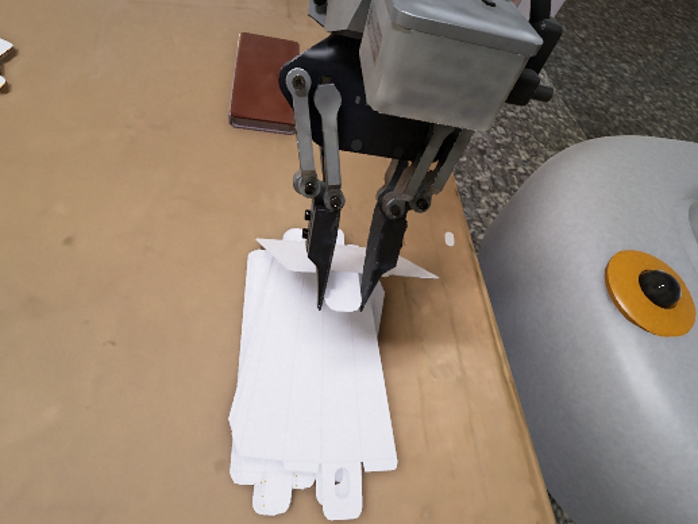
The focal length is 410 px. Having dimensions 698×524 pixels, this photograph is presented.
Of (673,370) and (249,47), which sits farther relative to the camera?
(249,47)

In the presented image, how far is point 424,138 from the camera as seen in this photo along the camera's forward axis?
0.184m

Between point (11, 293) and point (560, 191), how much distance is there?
57.6 centimetres

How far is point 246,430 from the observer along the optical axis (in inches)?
13.13

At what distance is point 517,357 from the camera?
1.646ft

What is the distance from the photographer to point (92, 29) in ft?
1.727

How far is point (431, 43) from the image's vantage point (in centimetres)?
10.5

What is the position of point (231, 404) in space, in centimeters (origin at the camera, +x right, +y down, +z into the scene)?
(-10.1, 12.3, 35.2)

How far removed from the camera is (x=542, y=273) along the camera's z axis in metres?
0.470

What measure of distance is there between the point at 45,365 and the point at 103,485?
10.9 centimetres

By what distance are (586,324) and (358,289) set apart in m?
0.302

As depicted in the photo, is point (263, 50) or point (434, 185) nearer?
point (434, 185)

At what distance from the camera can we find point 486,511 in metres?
0.352

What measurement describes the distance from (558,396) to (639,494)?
10.3cm

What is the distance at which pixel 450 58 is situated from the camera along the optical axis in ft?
0.354

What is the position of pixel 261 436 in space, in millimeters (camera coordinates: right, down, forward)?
(-72, 143, 334)

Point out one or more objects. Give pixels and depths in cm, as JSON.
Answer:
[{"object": "carton blank", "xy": [300, 381], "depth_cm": 36.2}]

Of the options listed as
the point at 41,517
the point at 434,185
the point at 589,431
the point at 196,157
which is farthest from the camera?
the point at 196,157
